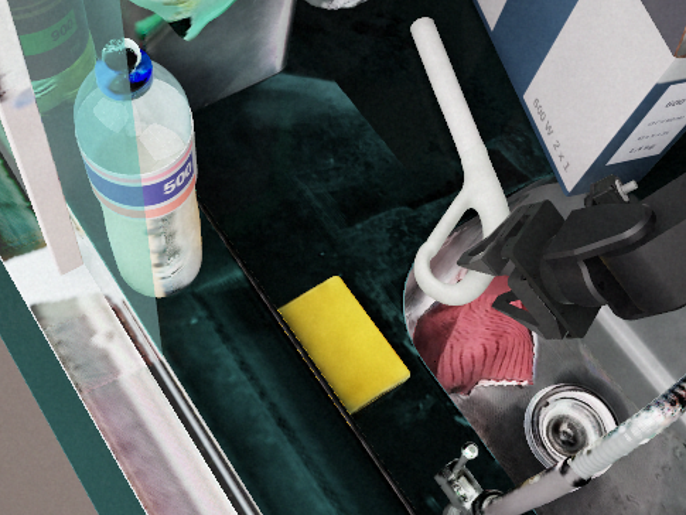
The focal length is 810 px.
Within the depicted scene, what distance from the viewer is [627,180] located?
84.0 centimetres

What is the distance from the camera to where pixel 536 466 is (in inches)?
33.94

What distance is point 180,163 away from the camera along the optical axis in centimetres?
42.6

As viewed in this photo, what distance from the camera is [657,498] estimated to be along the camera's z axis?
2.843 feet

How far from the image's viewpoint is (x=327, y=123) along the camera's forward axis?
2.705 feet

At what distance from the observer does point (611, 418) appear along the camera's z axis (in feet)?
2.953

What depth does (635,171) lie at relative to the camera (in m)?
0.827

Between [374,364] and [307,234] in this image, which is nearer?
[374,364]

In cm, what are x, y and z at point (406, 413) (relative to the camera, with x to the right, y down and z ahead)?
(5.5, 13.4, 70.3)

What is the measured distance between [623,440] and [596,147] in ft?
1.250

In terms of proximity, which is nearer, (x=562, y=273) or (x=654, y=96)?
(x=562, y=273)

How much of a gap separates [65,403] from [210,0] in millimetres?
319

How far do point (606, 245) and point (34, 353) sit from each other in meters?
0.402

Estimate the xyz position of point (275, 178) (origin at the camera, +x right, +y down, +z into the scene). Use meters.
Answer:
(-0.066, -0.076, 0.786)

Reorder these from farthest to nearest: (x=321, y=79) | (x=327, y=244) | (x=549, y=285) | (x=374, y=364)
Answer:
1. (x=321, y=79)
2. (x=327, y=244)
3. (x=374, y=364)
4. (x=549, y=285)

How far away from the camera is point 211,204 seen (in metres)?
0.763

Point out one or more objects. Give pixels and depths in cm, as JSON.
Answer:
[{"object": "chrome tap", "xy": [658, 415], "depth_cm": 44.3}, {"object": "white loop handle", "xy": [439, 67], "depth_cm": 84.6}]

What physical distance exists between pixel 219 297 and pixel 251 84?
33.2cm
